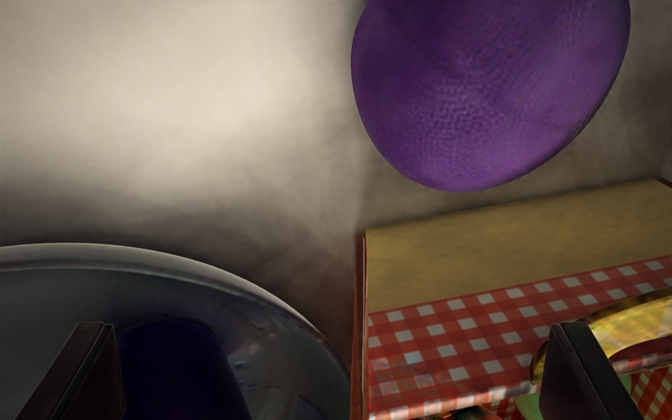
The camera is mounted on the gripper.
Are my finger tips less than 5 inches off from the surface at <488, 106>?
Yes
lateral delta fingertips to the surface at <269, 295>
I need it in inches. A rough figure will do.
Left 1 inch
What's the fingertip-to-target distance if the target is the surface at <19, 232>, in inches? A rough figure will do.
6 inches
What's the distance to the surface at <269, 295> from the camera position, in inches? A rough figure will do.
10 inches
